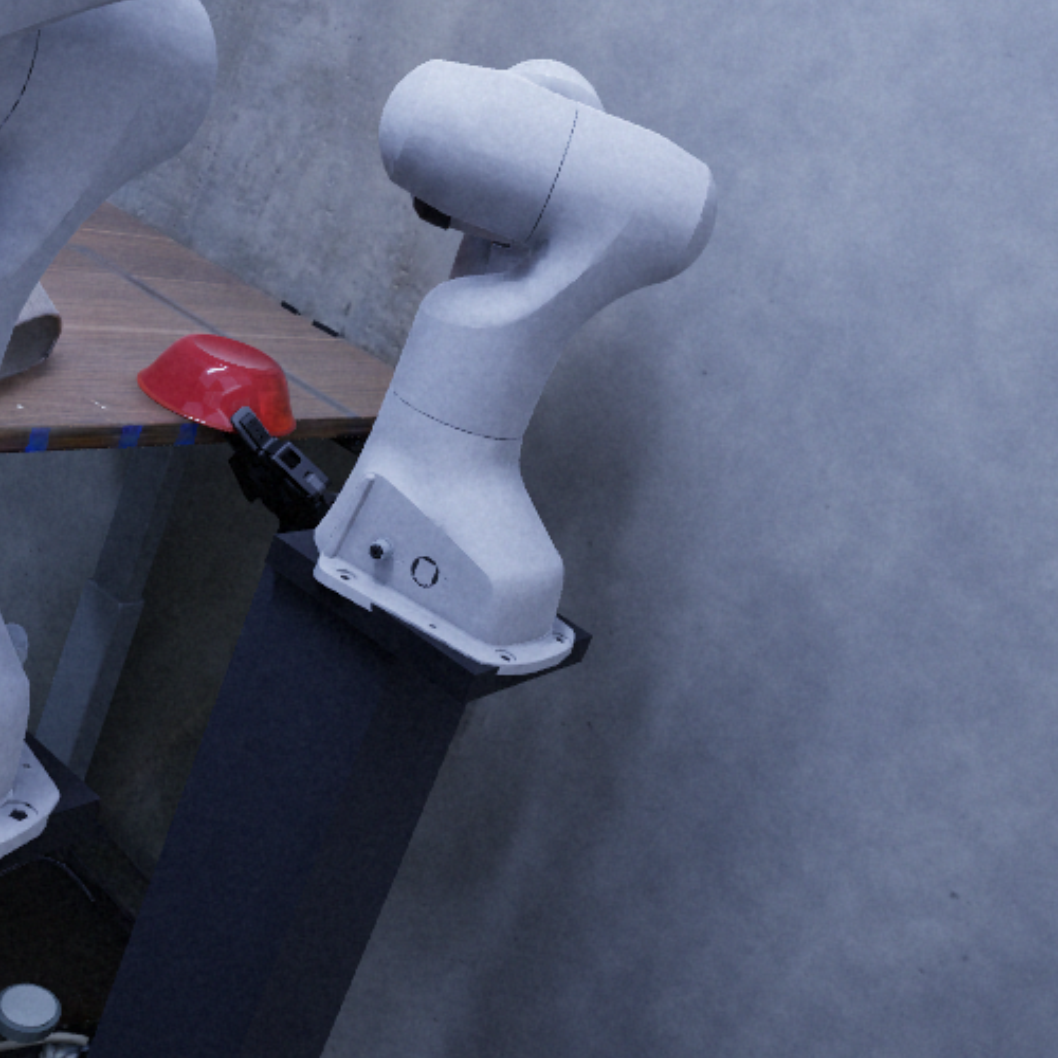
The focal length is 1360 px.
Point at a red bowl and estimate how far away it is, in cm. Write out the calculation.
Location: (197, 365)
Endpoints: (154, 360), (291, 406)
Size in the image = √((291 − 154)² + (406 − 360)²) = 145 px
Physical size ≈ 13.7 cm
Distance = focal length × physical size ÷ size in the image = 1360 × 13.7 ÷ 145 = 128.5 cm
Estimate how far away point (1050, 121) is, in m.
1.285
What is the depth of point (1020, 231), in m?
1.299
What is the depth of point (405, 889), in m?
1.704
